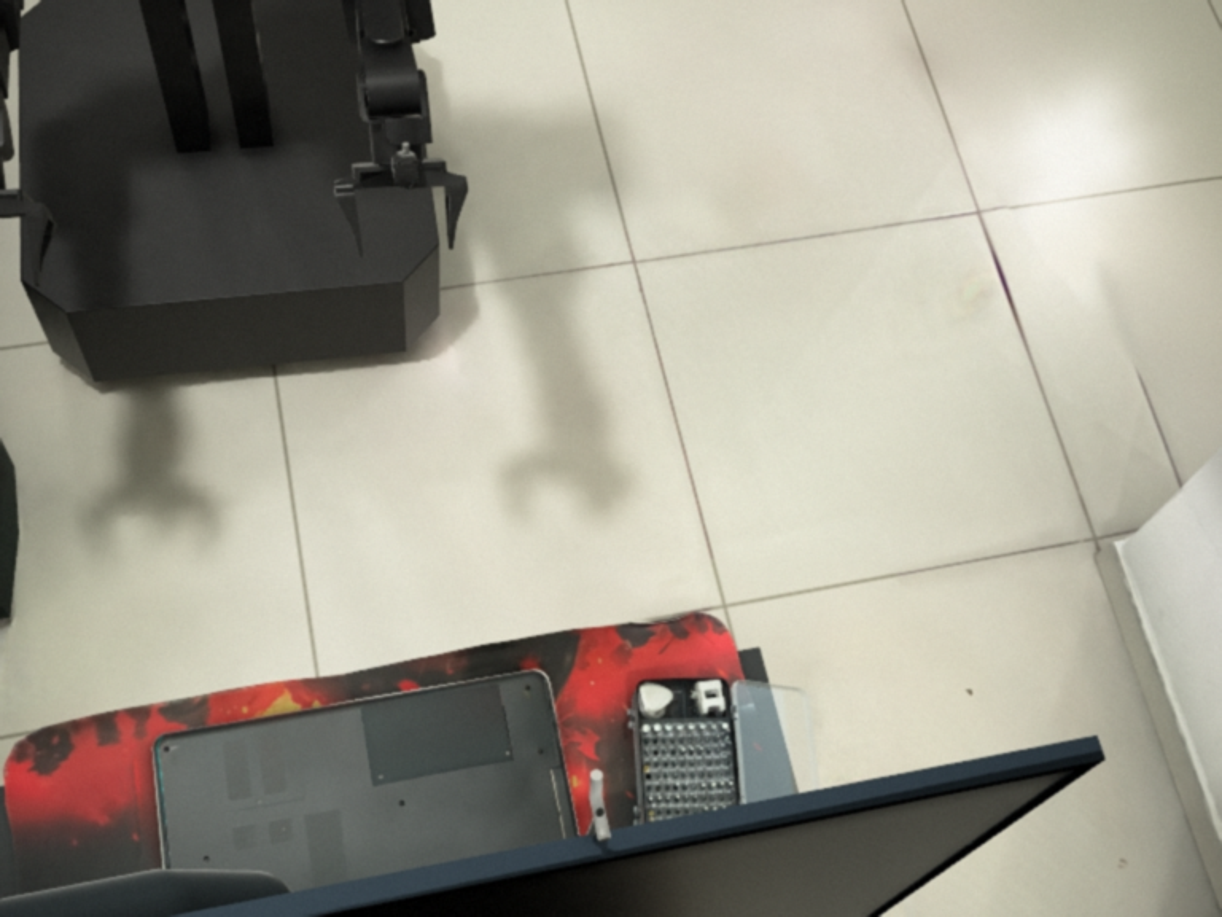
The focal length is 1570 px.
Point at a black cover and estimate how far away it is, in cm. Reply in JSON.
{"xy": [425, 731], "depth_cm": 150.0}
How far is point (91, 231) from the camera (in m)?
2.316
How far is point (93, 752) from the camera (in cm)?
148.5
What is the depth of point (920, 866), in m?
1.033
